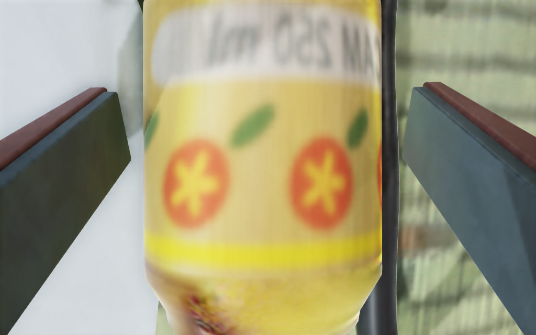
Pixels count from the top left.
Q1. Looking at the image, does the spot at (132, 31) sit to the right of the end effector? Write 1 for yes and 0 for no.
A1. 0

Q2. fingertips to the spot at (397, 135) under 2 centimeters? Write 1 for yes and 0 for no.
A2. 0

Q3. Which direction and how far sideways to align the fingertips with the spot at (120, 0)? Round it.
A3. It comes to 0.04 meters left.

